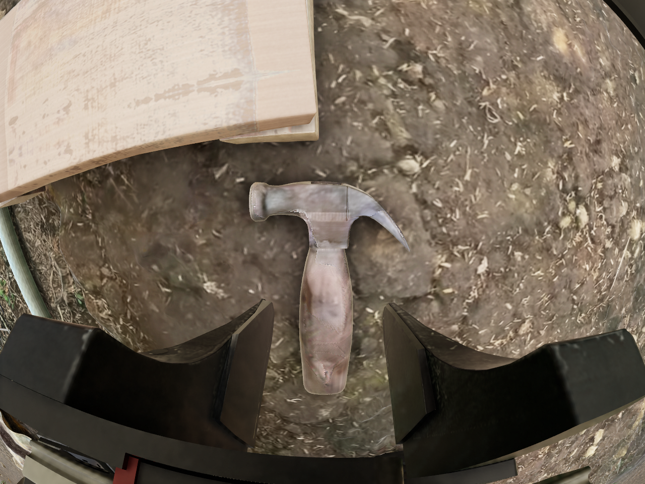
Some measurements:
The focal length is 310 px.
<question>From the camera, how far is the surface at (525, 190)?</question>
<answer>9.2 inches</answer>
<question>Let me know the depth of the pale green hose near (27, 290).</question>
<answer>10.2 inches</answer>
<question>At what distance from the camera does the surface at (66, 288) appear?</question>
<answer>10.8 inches</answer>
<question>the depth at the surface at (123, 174)?</question>
<answer>8.5 inches</answer>
<question>Find the distance between the surface at (566, 107) and the camera.</question>
<answer>8.2 inches</answer>
